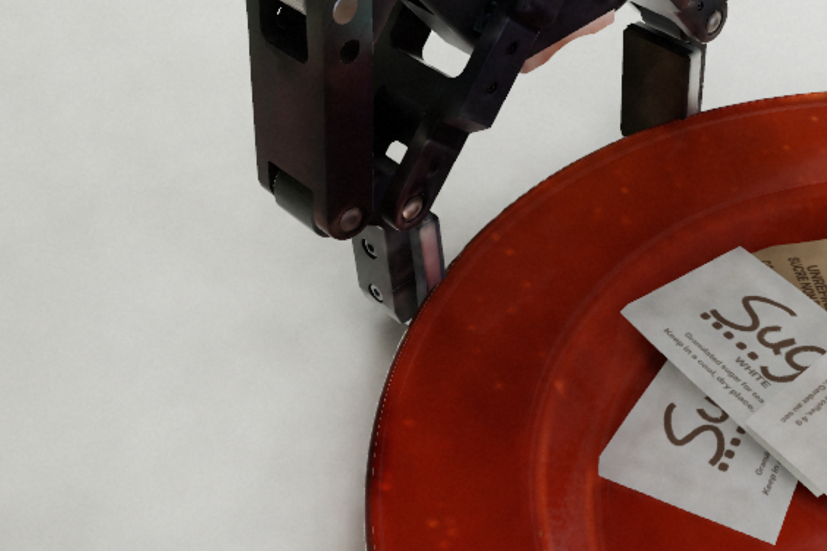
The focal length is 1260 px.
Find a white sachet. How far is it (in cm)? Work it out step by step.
Position in the image: (669, 434)
Edges: (627, 415), (797, 483)
Size in pixels = sqrt((797 - 627)^2 + (483 - 415)^2) = 183 px
Actual size ≈ 4.0 cm
Distance from the camera = focal length * actual size / size in pixels = 1260 * 4.0 / 183 = 27.5 cm
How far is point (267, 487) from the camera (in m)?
0.28
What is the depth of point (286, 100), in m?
0.25
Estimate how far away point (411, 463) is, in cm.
25.8
